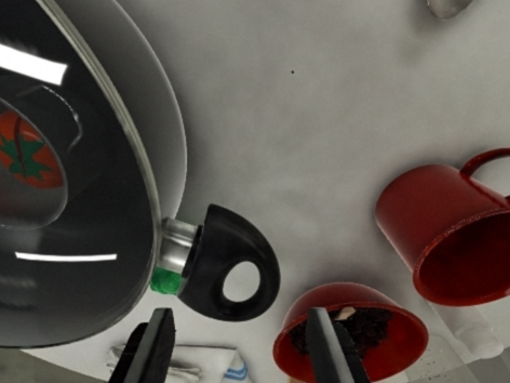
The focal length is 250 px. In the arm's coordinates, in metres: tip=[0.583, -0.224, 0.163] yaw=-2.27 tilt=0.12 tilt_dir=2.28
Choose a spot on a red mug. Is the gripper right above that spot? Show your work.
Red mug: pixel (444, 233)
Where the gripper would land: (245, 184)
Gap right in the image ≈ 0.126 m
Gap up in the image ≈ 0.009 m (measured in the arm's xy plane; from this camera angle, the point appears below the landing spot)
Image right, in the arm's axes = (cos(yaw), sin(yaw)) = (cos(-2.27), sin(-2.27)) = (-0.644, -0.765)
Image up, in the arm's axes = (-sin(yaw), cos(yaw)) = (0.765, -0.644)
Move = gap right × image right + gap up × image up = 0.126 × (-0.644, -0.765) + 0.009 × (0.765, -0.644) = (-0.074, -0.102) m
Target = tip + move = (0.583, -0.224) + (-0.074, -0.102) = (0.509, -0.326) m
Length of the move = √((-0.074)² + (-0.102)²) = 0.126 m
Lined up (within 0.02 m)? 0.126 ≥ 0.02, so no
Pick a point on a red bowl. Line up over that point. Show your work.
Red bowl: pixel (391, 351)
Where the gripper would land: (245, 184)
Gap right in the image ≈ 0.177 m
Gap up in the image ≈ -0.199 m
Image right, in the arm's axes = (cos(yaw), sin(yaw)) = (cos(-2.27), sin(-2.27)) = (-0.644, -0.765)
Image up, in the arm's axes = (-sin(yaw), cos(yaw)) = (0.765, -0.644)
Move = gap right × image right + gap up × image up = 0.177 × (-0.644, -0.765) + (-0.199) × (0.765, -0.644) = (-0.266, -0.007) m
Target = tip + move = (0.583, -0.224) + (-0.266, -0.007) = (0.317, -0.231) m
Length of the move = √((-0.266)² + (-0.007)²) = 0.266 m
Already lined up (within 0.02 m)? 0.266 ≥ 0.02, so no
